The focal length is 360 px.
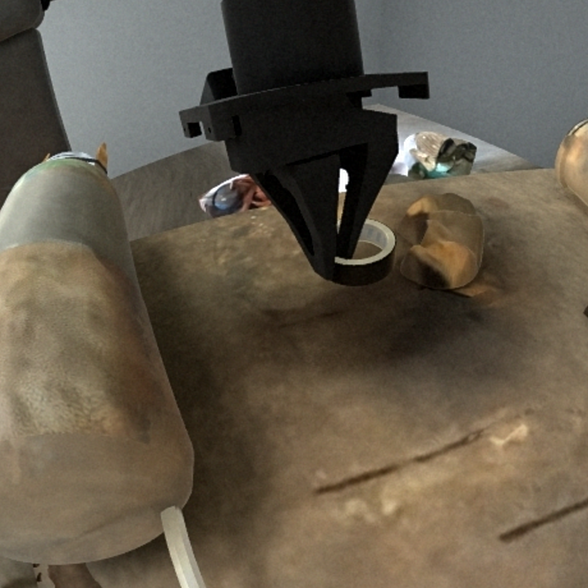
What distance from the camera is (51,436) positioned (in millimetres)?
92

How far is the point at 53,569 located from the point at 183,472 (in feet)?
0.471

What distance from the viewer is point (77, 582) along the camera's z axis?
14.0 centimetres

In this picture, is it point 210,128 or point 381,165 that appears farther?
point 381,165

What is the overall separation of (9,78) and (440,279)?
0.652 m

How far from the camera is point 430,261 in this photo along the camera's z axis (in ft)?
0.930

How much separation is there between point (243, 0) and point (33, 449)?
0.171 m

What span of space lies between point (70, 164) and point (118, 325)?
21.7cm

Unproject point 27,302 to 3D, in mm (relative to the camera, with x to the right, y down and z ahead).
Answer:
(-113, 2, 125)

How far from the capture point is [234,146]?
0.119 metres

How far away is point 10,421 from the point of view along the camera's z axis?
0.087 meters

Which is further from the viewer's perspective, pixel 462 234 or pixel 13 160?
pixel 13 160

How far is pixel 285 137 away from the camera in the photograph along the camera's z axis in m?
0.120

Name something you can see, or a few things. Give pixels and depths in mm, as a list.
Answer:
- large cylinder (60, 343): 117 mm

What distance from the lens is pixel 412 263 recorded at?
0.962 ft

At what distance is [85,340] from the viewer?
0.414ft

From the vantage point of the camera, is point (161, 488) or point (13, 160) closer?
point (161, 488)

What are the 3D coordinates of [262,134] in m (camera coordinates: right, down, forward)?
(-0.012, -0.054, 0.114)
